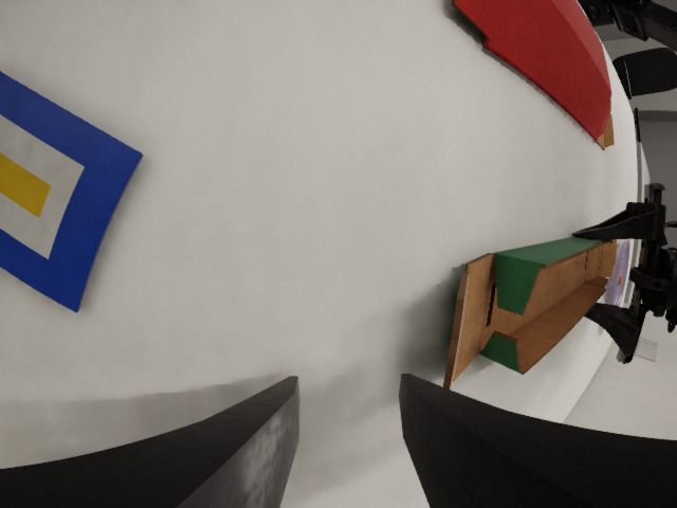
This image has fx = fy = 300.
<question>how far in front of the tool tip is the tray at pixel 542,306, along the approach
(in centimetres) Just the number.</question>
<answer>10.3</answer>
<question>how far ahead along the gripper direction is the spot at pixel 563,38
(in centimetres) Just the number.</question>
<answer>8.1</answer>
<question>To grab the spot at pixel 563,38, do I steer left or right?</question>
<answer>right</answer>
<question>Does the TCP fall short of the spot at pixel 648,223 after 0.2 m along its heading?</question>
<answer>nope</answer>
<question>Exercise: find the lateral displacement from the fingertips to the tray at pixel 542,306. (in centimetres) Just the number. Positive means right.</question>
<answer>+15.2</answer>
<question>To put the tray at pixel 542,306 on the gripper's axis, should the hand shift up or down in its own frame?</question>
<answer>down</answer>
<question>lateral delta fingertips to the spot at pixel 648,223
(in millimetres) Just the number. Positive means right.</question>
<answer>+247</answer>
